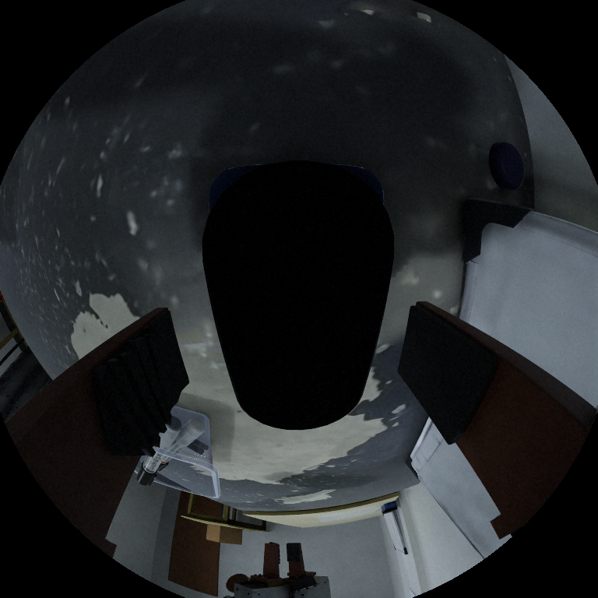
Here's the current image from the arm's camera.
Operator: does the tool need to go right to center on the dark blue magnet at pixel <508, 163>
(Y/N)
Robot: Y
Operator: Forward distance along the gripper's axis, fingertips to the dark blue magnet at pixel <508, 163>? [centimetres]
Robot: 2.8 cm
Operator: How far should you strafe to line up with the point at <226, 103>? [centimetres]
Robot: 3.1 cm left
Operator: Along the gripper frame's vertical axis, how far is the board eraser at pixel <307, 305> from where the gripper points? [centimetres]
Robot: 1.2 cm up
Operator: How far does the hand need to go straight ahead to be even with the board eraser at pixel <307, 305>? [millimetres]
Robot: 5 mm
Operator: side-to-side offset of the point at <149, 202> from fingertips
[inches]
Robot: 3.0 in left
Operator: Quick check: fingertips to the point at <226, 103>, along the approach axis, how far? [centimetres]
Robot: 4.0 cm
